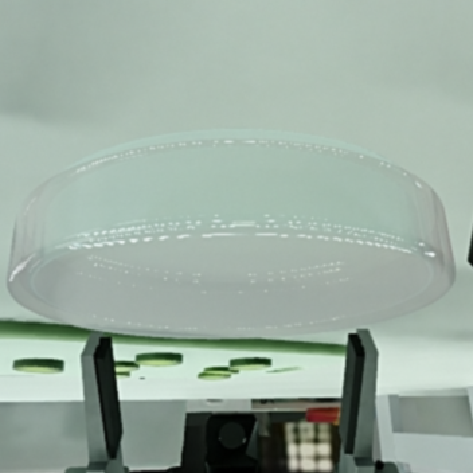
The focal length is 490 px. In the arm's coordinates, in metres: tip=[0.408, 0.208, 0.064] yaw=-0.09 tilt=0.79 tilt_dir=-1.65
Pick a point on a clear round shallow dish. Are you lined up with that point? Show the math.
Clear round shallow dish: at (280, 270)
Spot straight below the gripper: (229, 147)
Offset right in the picture ≈ 0.010 m
Offset up in the picture ≈ -0.017 m
Picture right, in the arm's axes = (cos(yaw), sin(yaw)) = (cos(-0.09), sin(-0.09)) = (0.996, -0.090)
Picture up, in the arm's axes = (-sin(yaw), cos(yaw)) = (0.090, 0.996)
Move = offset right × picture right + offset up × picture up = 0.010 × (0.996, -0.090) + (-0.017) × (0.090, 0.996) = (0.008, -0.018) m
New position = tip + move = (0.408, 0.208) + (0.008, -0.018) = (0.416, 0.190) m
Length of the move = √(0.008² + (-0.018)²) = 0.01970 m
Lined up (within 0.02 m)? 0.01970 < 0.02, so yes
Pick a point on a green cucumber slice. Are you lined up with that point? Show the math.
Green cucumber slice: at (53, 363)
Spot straight below the gripper: (229, 147)
Offset right in the picture ≈ -0.117 m
Offset up in the picture ≈ -0.261 m
Picture right, in the arm's axes = (cos(yaw), sin(yaw)) = (cos(-0.09), sin(-0.09)) = (0.996, -0.090)
Picture up, in the arm's axes = (-sin(yaw), cos(yaw)) = (0.090, 0.996)
Move = offset right × picture right + offset up × picture up = -0.117 × (0.996, -0.090) + (-0.261) × (0.090, 0.996) = (-0.140, -0.249) m
New position = tip + move = (0.408, 0.208) + (-0.140, -0.249) = (0.268, -0.041) m
Length of the move = √((-0.140)² + (-0.249)²) = 0.286 m
Lined up (within 0.02 m)? 0.286 ≥ 0.02, so no
